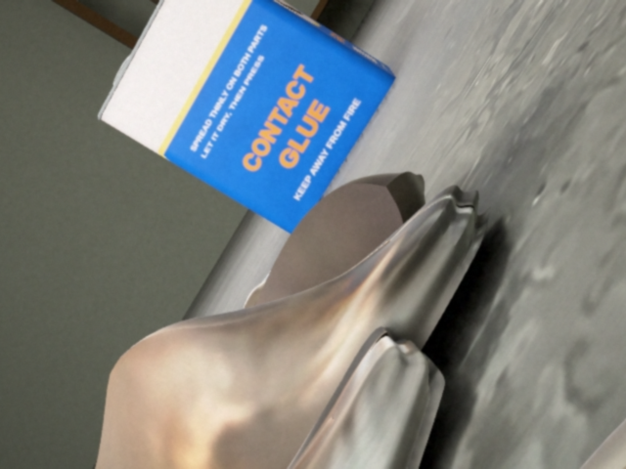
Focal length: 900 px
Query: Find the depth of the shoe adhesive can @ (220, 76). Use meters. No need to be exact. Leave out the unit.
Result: 1.01
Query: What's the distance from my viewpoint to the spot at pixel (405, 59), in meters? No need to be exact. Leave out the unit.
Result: 1.04
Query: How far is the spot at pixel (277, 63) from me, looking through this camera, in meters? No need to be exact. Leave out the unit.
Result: 1.01
